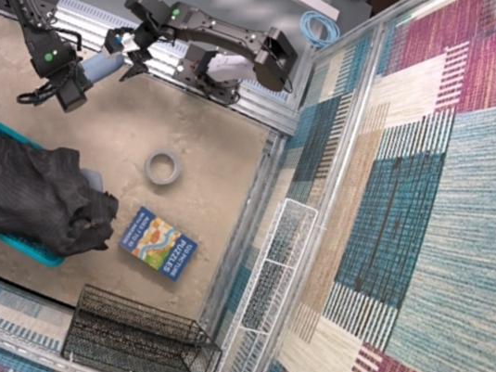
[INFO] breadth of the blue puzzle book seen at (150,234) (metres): 0.12
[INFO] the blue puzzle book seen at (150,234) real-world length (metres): 0.20
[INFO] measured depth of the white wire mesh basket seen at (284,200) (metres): 0.89
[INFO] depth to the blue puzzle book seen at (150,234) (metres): 1.13
